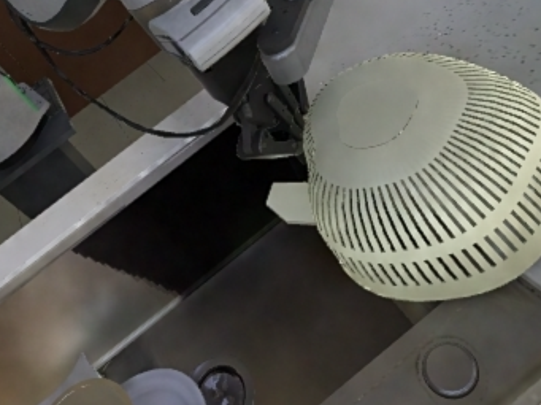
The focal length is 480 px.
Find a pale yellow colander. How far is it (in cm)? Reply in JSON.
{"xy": [418, 113], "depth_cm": 36.6}
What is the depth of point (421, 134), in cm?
35.6
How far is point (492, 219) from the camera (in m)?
0.342
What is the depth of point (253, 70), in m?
0.367
